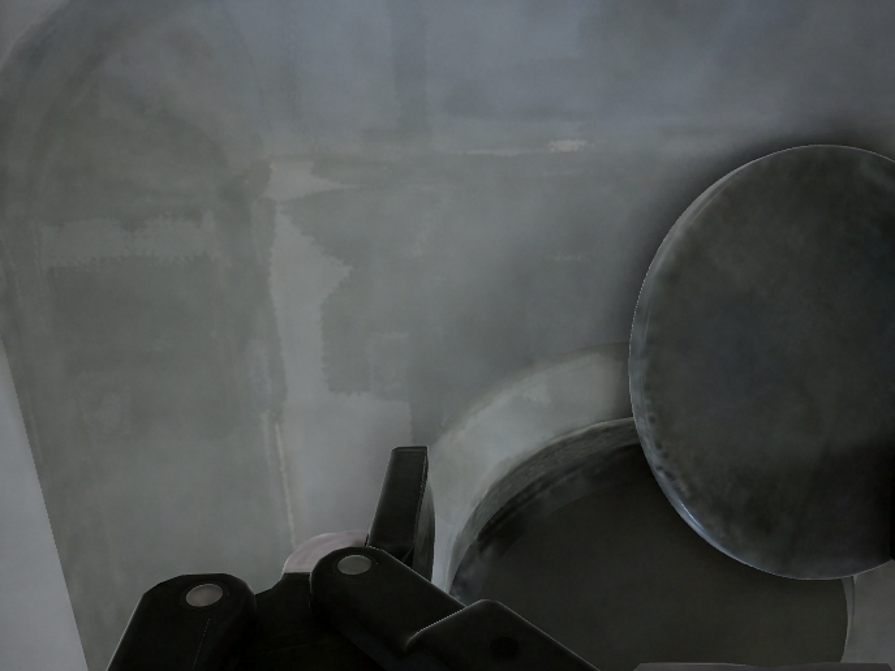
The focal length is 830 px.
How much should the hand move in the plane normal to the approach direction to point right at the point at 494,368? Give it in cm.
3.1 cm to the left; 1.8 cm up.

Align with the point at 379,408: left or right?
Left.

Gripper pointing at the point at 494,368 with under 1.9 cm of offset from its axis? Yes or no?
No.

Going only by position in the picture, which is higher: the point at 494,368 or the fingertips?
The point at 494,368.

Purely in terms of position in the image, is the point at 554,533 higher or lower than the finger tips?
Lower.

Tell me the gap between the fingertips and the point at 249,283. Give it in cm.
8.7 cm.

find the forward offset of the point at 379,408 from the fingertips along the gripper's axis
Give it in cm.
0.7 cm.

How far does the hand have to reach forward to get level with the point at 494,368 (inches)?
0.3 in.

